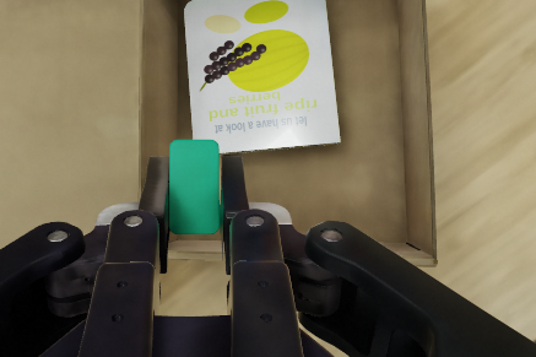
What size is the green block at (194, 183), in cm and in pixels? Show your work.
Actual size ≈ 2.8 cm
Opposite edges: (194, 140), (194, 234)
Size in pixels = 234 − 140 = 94 px
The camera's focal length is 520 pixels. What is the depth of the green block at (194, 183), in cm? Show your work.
Depth = focal length × actual size / size in pixels = 520 × 2.8 / 94 = 15.5 cm
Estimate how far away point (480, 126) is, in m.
0.30
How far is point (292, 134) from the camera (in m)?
0.31
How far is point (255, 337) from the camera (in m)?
0.09
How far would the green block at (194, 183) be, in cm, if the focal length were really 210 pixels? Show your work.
Depth = focal length × actual size / size in pixels = 210 × 2.8 / 94 = 6.3 cm
